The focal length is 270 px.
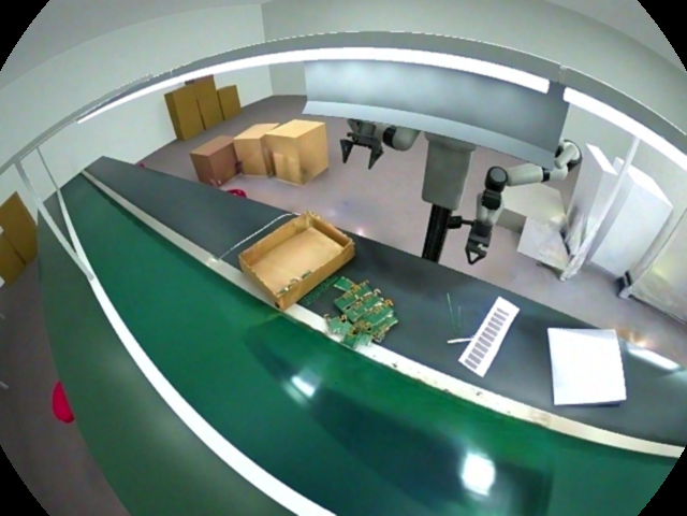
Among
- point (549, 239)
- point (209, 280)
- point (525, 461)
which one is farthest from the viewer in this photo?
point (549, 239)

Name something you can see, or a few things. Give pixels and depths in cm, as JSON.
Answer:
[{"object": "green conveyor belt", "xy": [215, 360], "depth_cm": 76.2}, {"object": "white slab", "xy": [581, 369], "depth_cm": 60.4}, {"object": "light brown box", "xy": [295, 257], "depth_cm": 104.4}]

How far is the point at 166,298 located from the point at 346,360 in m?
0.77

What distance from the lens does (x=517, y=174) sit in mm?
620

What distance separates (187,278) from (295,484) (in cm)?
88.4

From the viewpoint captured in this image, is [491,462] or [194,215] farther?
[194,215]

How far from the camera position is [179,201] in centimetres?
144.5

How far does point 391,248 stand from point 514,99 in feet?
2.42

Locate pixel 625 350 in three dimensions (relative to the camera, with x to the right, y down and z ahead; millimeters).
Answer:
(1142, 376, 610)

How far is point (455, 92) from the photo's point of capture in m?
0.46

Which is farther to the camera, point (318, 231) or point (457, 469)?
point (318, 231)

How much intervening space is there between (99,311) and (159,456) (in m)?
0.78

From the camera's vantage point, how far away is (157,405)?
24.68 inches

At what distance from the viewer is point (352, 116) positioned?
1.985ft

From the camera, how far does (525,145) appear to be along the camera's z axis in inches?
17.61

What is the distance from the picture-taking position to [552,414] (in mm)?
545

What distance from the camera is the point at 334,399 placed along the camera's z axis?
0.68 meters

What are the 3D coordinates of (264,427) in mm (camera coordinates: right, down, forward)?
(-218, 466, 620)
